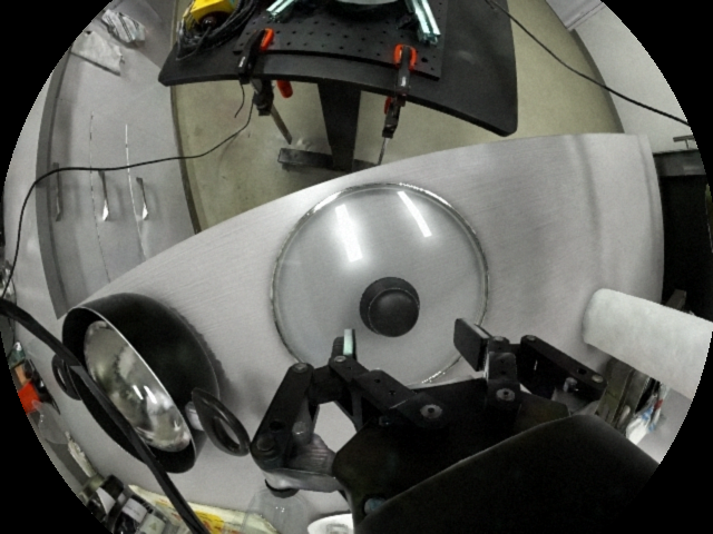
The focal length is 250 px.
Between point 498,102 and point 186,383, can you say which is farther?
point 498,102

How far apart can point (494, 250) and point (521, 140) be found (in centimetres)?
15.7

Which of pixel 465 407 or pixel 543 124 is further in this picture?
pixel 543 124

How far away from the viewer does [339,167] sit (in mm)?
1017

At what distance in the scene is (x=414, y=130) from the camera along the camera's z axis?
3.615ft

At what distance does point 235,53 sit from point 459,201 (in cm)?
38.5

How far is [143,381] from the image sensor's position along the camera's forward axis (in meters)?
0.263

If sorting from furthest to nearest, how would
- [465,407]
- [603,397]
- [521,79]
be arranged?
[521,79] → [603,397] → [465,407]

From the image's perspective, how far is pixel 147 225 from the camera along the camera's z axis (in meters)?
0.683

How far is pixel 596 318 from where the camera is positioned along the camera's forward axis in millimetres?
263

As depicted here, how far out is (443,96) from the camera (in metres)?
0.273

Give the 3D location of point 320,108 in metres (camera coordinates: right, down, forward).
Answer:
(-0.180, -0.791, 1.061)

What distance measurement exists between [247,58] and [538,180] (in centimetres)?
40.9

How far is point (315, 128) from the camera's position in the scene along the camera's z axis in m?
1.077

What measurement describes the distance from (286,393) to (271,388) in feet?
0.770

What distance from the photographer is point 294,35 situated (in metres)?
0.238

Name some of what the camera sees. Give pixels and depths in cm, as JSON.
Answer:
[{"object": "paper towel roll", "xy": [633, 319], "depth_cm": 19.1}]

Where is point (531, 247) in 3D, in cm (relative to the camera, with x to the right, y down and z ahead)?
(22.9, -2.5, 27.0)
